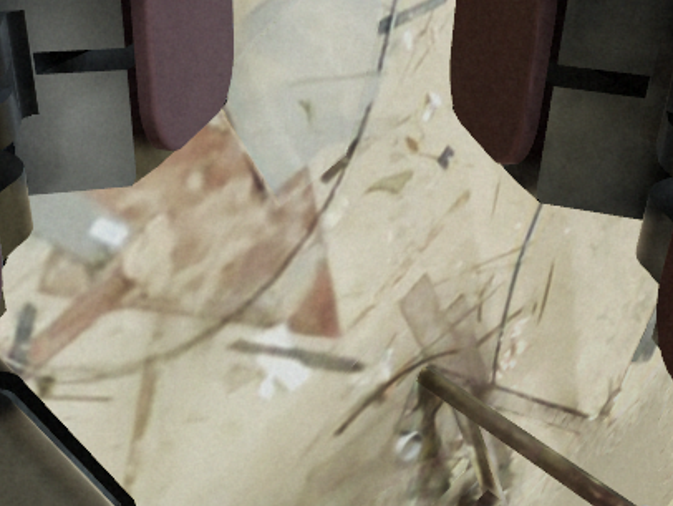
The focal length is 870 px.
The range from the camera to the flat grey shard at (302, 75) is 1.476 meters.
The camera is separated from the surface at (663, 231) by 0.097 meters.
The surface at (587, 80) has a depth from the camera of 0.109 meters.
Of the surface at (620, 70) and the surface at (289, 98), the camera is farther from the surface at (289, 98).
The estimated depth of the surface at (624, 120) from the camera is 0.105 meters.
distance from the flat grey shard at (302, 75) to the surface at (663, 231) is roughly 1.413 meters
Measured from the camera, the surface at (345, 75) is 1.545 meters away.
